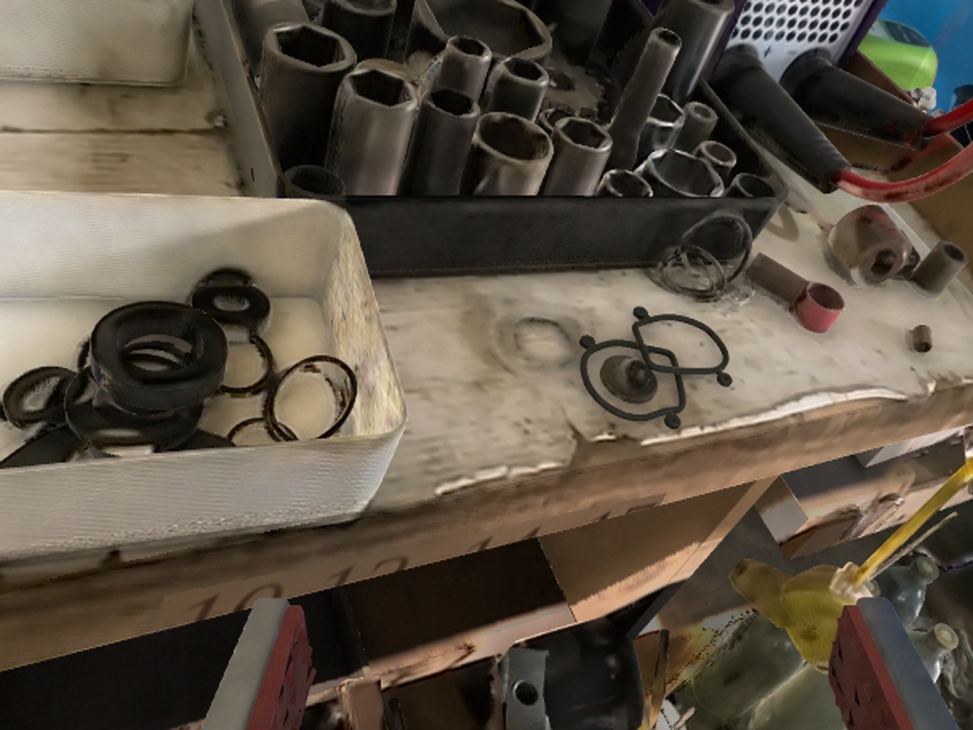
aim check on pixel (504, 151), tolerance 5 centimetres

yep

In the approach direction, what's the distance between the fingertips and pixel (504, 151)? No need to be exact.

24 centimetres

